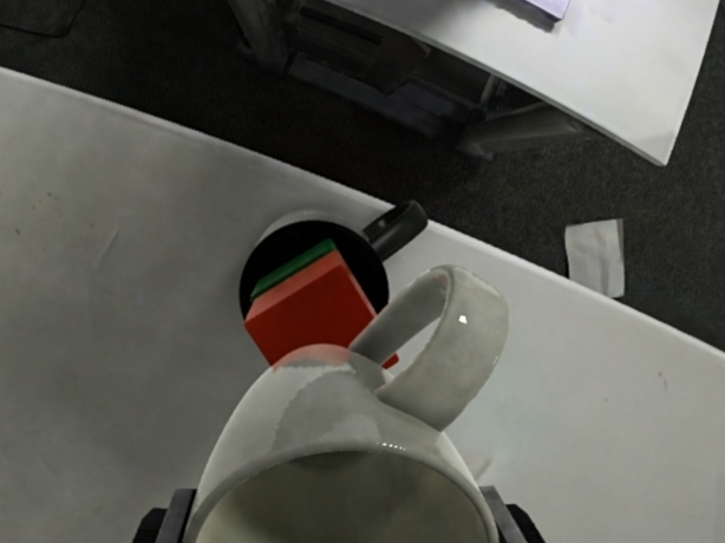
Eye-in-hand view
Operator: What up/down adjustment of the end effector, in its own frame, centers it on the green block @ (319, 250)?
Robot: up by 0.043 meters
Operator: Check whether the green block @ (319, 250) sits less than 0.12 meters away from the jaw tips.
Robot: no
